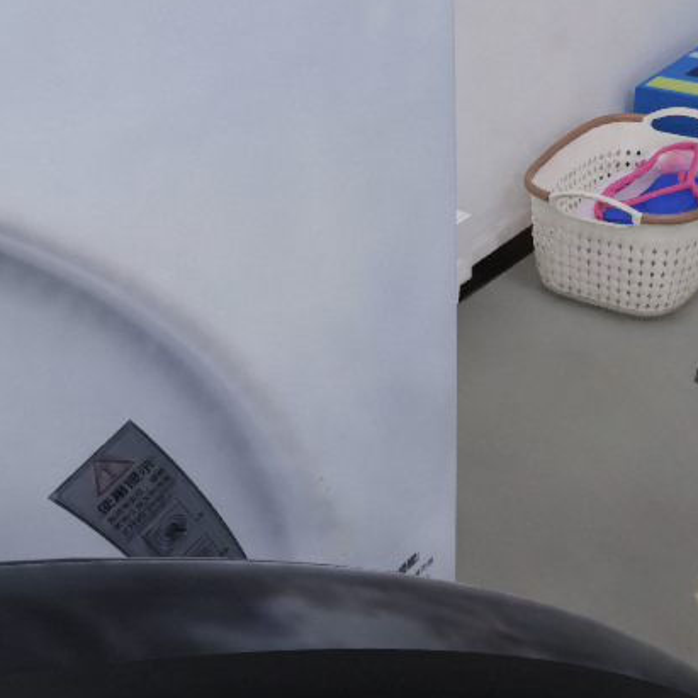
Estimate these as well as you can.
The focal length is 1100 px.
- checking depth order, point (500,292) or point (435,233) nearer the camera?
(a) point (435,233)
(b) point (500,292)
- (a)
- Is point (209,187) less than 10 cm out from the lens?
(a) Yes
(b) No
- (b)
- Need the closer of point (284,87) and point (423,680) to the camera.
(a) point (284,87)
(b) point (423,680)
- (b)
